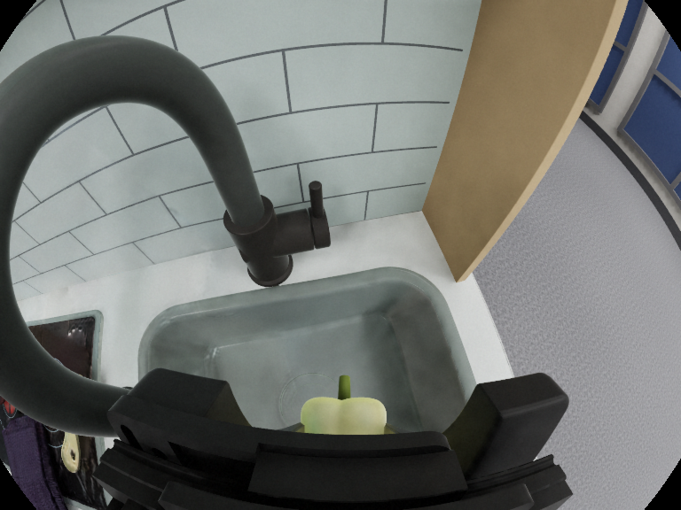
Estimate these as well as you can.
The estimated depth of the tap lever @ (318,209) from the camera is 163 millimeters.
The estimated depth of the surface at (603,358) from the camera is 706 millimeters.
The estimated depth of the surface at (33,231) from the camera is 124 millimeters.
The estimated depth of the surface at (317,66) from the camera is 114 millimeters.
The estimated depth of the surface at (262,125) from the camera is 136 millimeters.
